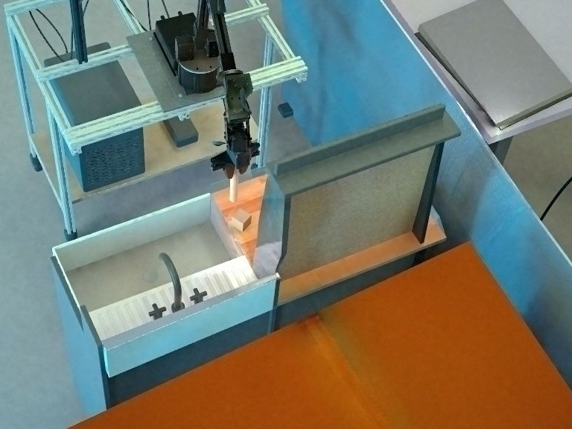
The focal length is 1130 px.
- Identify the one closer to the camera: the surface at column 451, row 27 or the surface at column 532, row 132.
- The surface at column 451, row 27 is the nearer one.
- Say the depth of the laptop at column 510, row 73. I need it in cm.
- Estimated at 234 centimeters.
- what's the real distance the laptop at column 510, row 73 to the surface at column 451, row 27
I need it in cm.
- They're about 17 centimeters apart.
- Which is farther from the spot the photo was taken from, the surface at column 230, row 56 or the surface at column 190, row 167?
- The surface at column 190, row 167 is farther.
- How far is the surface at column 70, row 281 from where the picture was taken in cm?
- 229 centimeters.
- Tell me the distance between the surface at column 91, row 263 and the surface at column 230, row 56. I need it in cm.
- The distance is about 56 centimeters.
